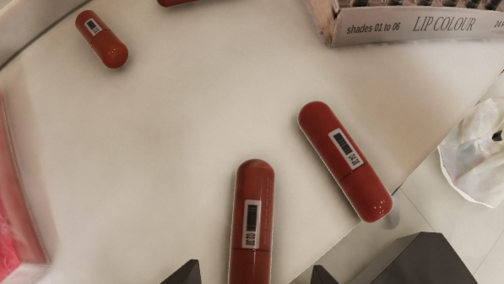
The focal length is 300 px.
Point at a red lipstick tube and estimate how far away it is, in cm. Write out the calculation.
Position in the image: (261, 179)
Opposite edges: (231, 233), (272, 235)
Apparent size = √((272 - 231)² + (235 - 233)²) = 41 px
Real size ≈ 2.1 cm
Depth = focal length · real size / apparent size = 300 · 2.1 / 41 = 15.4 cm
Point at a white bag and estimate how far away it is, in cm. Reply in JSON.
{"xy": [469, 148], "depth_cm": 110.3}
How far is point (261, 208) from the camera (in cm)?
15.0
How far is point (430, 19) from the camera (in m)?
0.195
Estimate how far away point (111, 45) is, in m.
0.184
